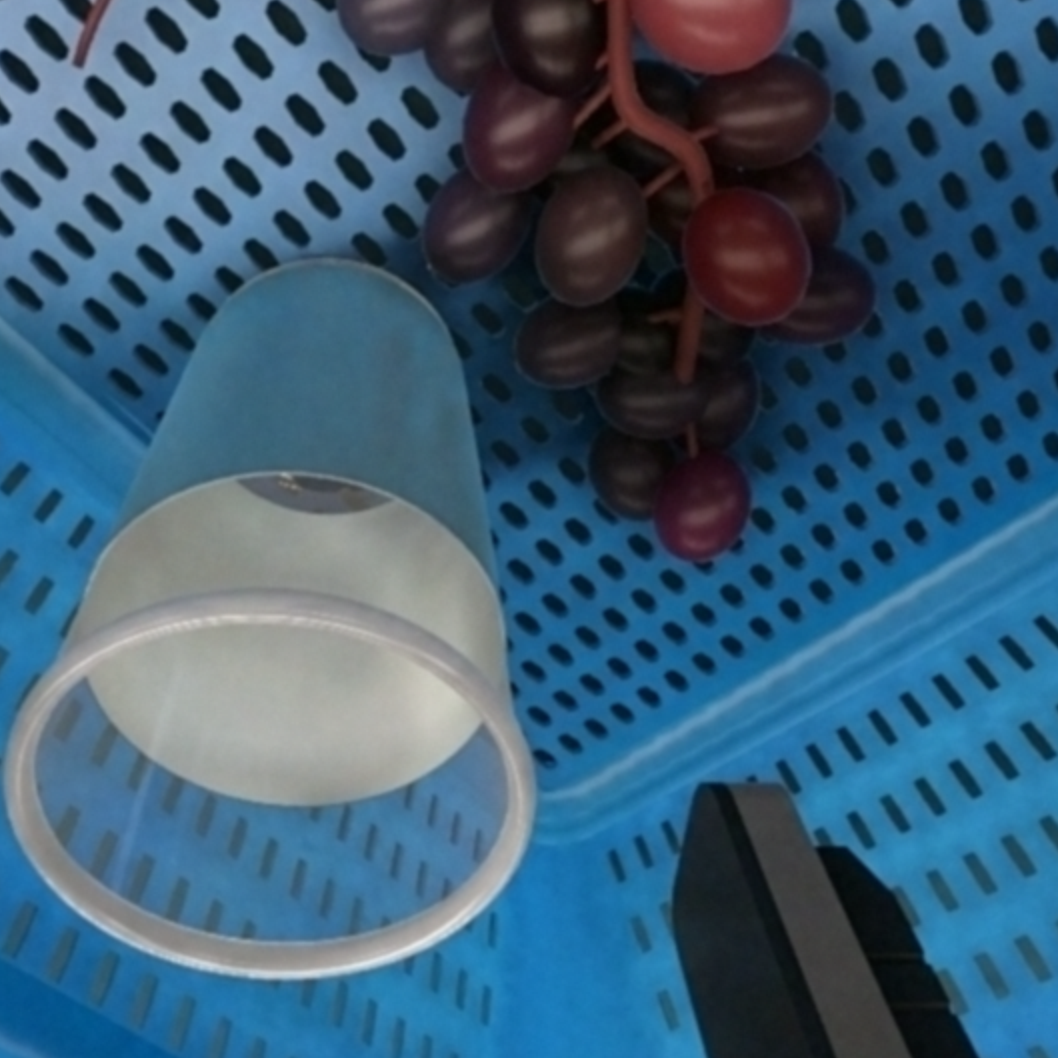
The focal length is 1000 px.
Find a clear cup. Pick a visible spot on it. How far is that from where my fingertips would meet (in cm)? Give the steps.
Where the fingertips would meet: pixel (275, 815), depth ≈ 9.9 cm
Clear cup: pixel (255, 691), depth ≈ 15.0 cm
Ahead = object depth - fingertip depth = 15.0 - 9.9 = 5.1 cm
Right of the fingertips ≈ -0.9 cm
Down from the fingertips ≈ -0.3 cm
Total distance = √(ahead² + right² + down²) = √(5.1² + (-0.9)² + (-0.3)²) = 5.2 cm
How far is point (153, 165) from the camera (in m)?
0.168
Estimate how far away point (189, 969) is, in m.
0.158
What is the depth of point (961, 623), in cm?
20.8
